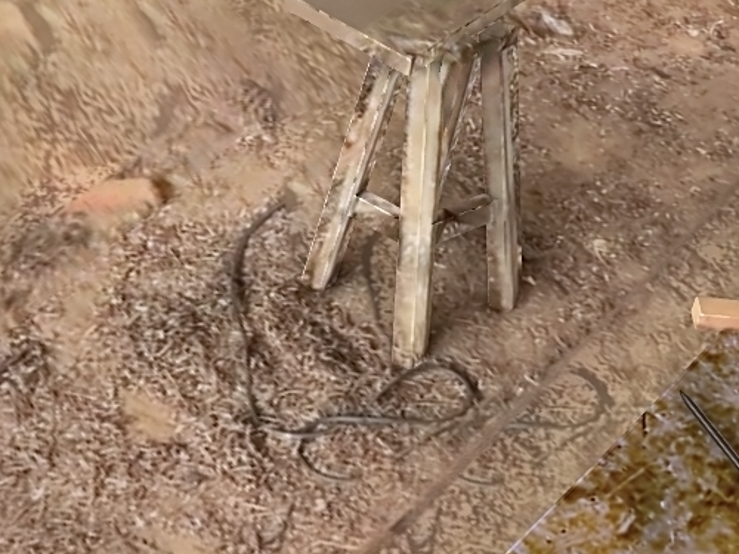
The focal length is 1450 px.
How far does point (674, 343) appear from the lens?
2088 millimetres

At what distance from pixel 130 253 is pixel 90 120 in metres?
0.32

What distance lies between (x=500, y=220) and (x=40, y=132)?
76.0cm

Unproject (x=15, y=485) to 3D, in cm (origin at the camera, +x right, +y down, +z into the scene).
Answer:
(-42.4, 25.0, 179.0)

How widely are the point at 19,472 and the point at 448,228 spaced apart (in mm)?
625

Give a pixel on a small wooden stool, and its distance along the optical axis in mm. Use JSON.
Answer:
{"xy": [414, 6], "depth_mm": 1825}

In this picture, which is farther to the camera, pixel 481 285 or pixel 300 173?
pixel 300 173

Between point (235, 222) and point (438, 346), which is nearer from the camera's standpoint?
point (438, 346)

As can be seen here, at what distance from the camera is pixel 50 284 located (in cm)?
204.6

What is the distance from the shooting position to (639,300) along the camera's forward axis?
2.15 m

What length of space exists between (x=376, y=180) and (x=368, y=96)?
0.47m

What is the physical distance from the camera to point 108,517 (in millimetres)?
1768

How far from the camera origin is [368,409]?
193.4 cm

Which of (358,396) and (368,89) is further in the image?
(358,396)

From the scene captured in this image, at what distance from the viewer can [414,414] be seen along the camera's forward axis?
1.94m

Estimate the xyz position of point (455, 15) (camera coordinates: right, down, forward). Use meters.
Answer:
(0.109, -0.329, 1.820)

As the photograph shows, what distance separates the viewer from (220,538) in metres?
1.76

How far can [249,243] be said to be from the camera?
215.0 cm
